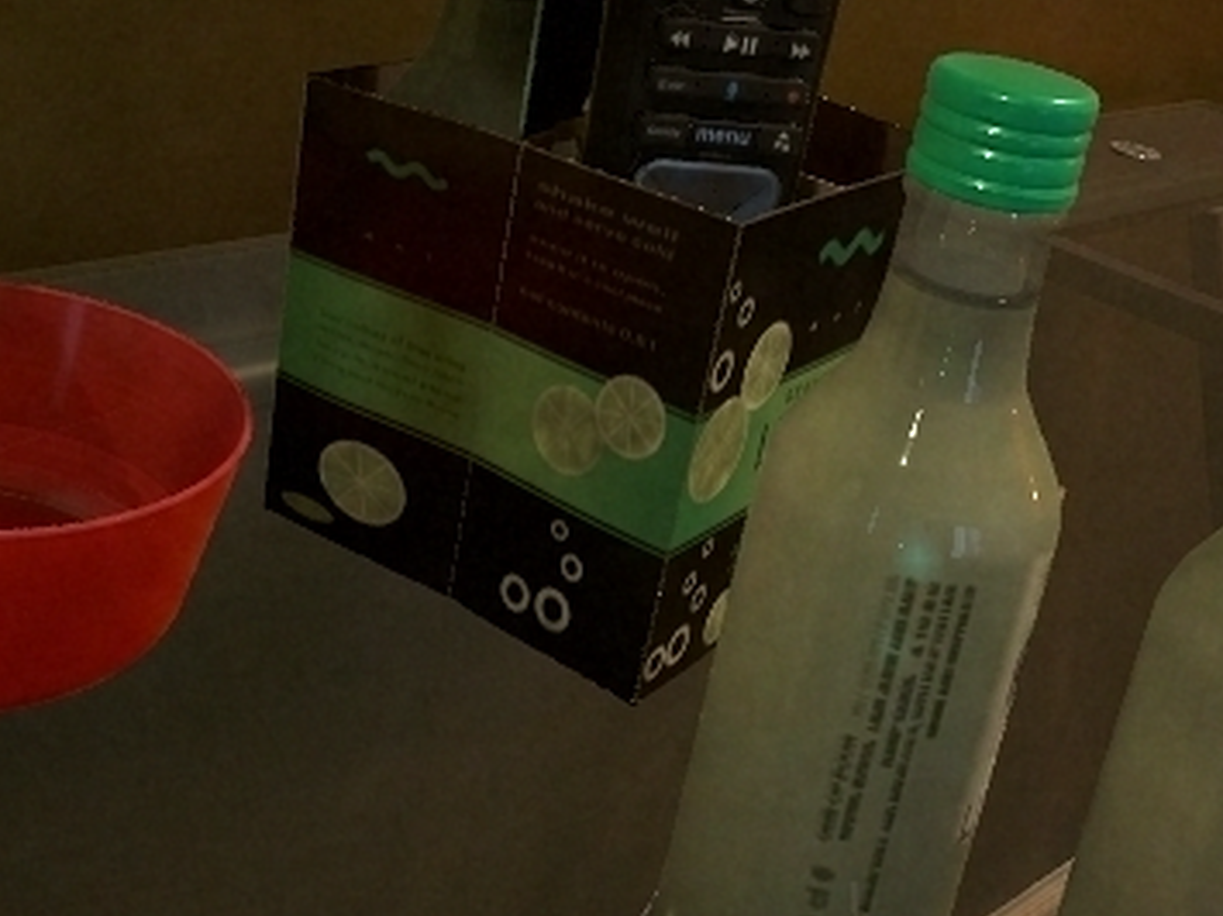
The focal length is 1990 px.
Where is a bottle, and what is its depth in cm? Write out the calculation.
Position in the image: (811, 886)
Opposite edges: (730, 586), (1022, 659)
Apparent span = sqrt((1022 - 730)^2 + (659 - 586)^2) = 301 px
True span ≈ 4.7 cm
Distance = focal length * true span / apparent span = 1990 * 4.7 / 301 = 31.1 cm
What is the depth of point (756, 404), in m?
0.42
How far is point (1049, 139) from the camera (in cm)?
28.7
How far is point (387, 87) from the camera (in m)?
0.47
